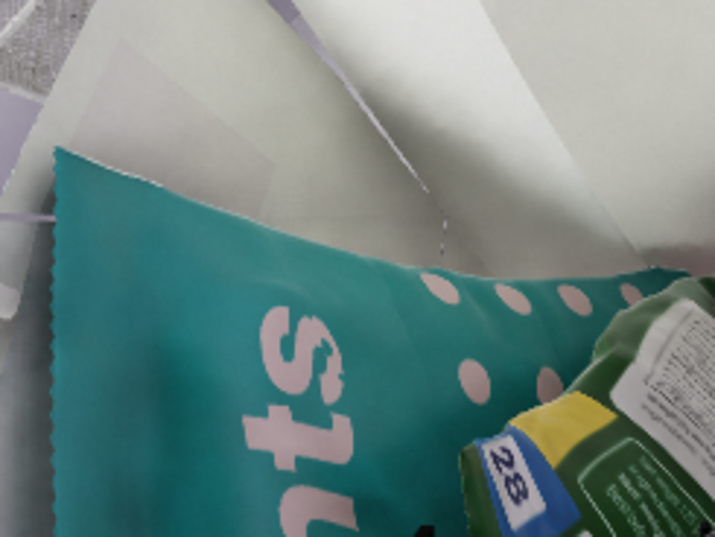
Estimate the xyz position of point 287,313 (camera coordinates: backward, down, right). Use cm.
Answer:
(-14.8, 0.7, -1.1)

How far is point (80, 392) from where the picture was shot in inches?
5.24

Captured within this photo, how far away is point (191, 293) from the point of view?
0.15 metres

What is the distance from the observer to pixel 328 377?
0.15 m

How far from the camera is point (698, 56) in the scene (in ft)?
0.58

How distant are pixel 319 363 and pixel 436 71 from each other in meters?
0.06

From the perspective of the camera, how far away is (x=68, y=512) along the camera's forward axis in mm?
126

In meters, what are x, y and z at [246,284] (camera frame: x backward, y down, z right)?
(-0.149, 0.002, -0.017)

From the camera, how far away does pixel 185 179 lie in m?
0.17

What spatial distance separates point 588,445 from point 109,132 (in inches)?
3.58

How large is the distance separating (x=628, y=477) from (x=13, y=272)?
0.09m

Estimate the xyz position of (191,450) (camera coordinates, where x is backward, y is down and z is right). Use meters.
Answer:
(-0.136, 0.025, -0.023)

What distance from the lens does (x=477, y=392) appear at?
0.550 ft

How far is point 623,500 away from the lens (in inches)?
4.34

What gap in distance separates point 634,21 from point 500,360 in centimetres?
6.5

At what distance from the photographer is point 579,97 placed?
165 millimetres

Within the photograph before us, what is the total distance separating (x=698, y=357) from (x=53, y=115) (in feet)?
0.35

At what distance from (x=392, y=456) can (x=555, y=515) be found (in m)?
0.05
